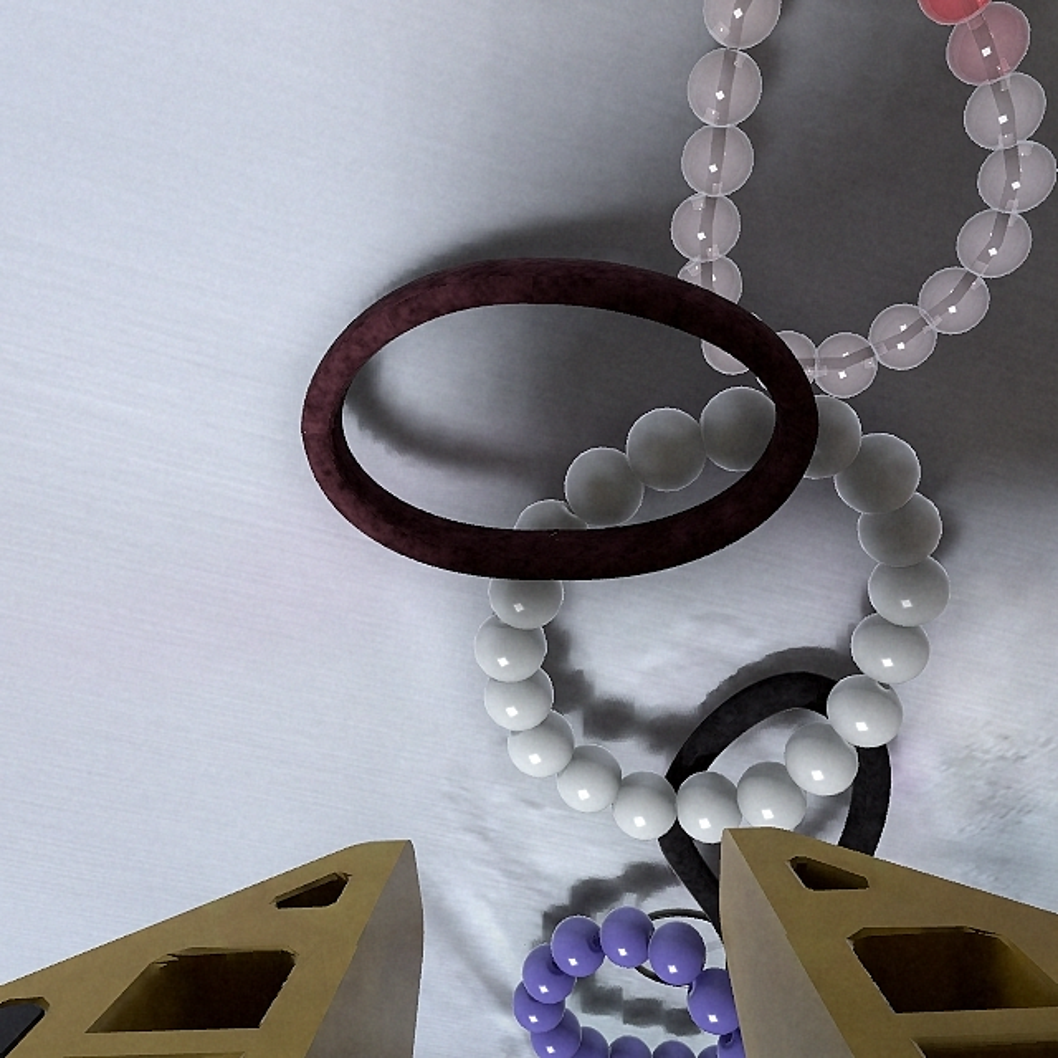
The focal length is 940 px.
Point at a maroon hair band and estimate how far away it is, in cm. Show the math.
Position in the image: (334, 453)
Edge pixels: (300, 419), (818, 419)
Size in pixels = 818 − 300 = 518 px
True size ≈ 5.9 cm
Distance from the camera = focal length × true size ÷ size in pixels = 940 × 5.9 ÷ 518 = 10.7 cm
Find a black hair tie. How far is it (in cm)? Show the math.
Position in the image: (757, 696)
Edge pixels: (674, 758), (833, 679)
Size in pixels = √((833 − 674)² + (758 − 679)²) = 178 px
True size ≈ 2.7 cm
Distance from the camera = focal length × true size ÷ size in pixels = 940 × 2.7 ÷ 178 = 14.3 cm
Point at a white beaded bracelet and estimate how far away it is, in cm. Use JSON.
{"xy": [855, 710], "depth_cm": 12.9}
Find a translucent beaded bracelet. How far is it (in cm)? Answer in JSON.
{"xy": [974, 52], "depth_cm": 9.3}
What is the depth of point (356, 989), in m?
0.07
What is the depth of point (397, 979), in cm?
8.4
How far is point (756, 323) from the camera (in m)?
0.10
